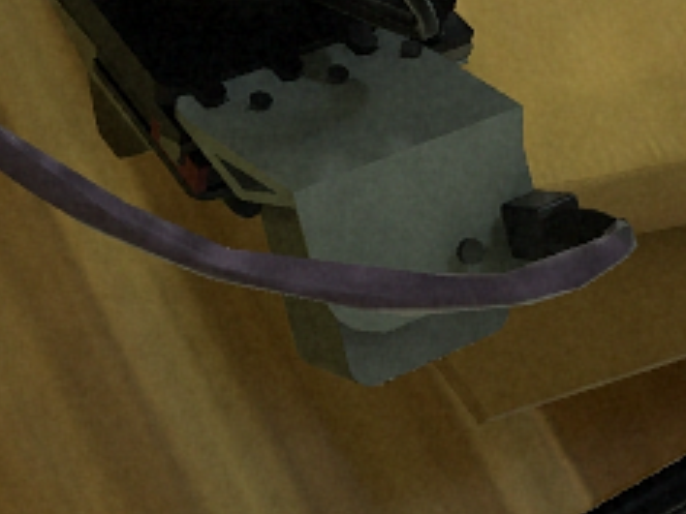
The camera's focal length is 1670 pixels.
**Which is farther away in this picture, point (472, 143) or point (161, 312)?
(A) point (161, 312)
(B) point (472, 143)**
A

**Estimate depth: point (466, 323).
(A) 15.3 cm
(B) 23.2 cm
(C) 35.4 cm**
C

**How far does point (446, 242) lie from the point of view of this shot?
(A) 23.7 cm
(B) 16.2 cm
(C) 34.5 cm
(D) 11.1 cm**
C

